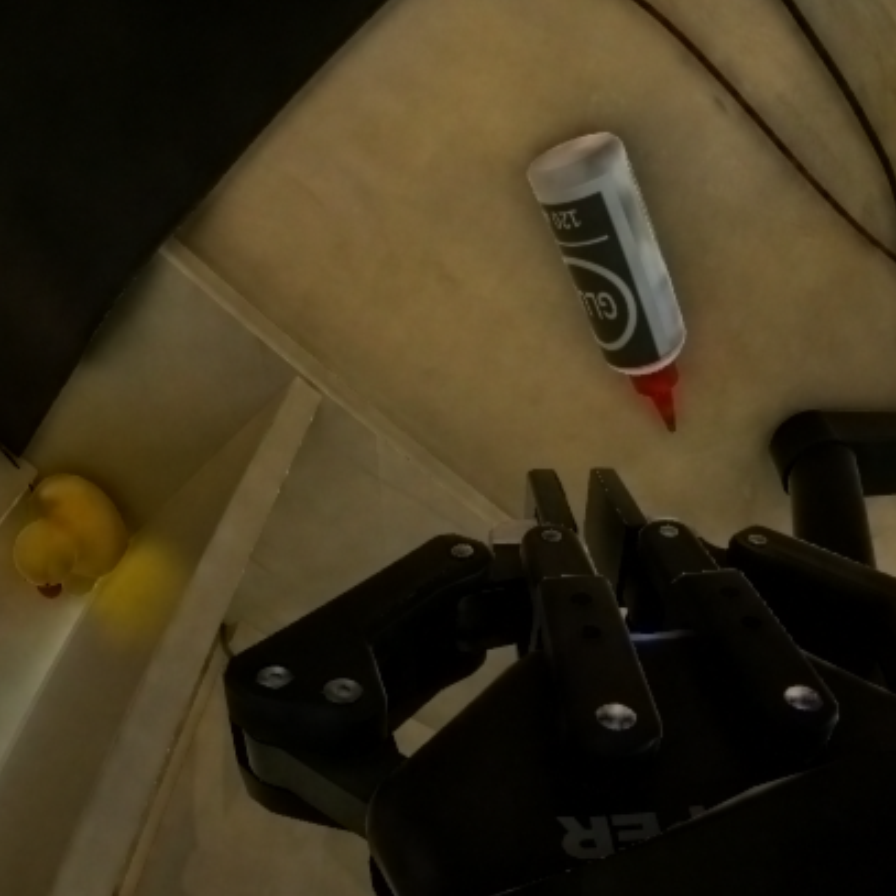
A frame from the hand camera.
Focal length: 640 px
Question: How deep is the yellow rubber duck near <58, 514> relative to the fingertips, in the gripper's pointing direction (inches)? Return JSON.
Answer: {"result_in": 6.9}

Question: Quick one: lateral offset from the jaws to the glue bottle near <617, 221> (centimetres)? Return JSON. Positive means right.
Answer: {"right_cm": 3.3}

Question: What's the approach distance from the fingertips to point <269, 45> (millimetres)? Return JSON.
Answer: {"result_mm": 117}

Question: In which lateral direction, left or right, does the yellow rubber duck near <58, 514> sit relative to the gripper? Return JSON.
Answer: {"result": "left"}

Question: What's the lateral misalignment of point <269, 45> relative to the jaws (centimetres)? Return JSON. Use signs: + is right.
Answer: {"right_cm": -11.1}

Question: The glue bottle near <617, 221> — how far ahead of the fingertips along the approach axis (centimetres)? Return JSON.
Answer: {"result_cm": 8.9}

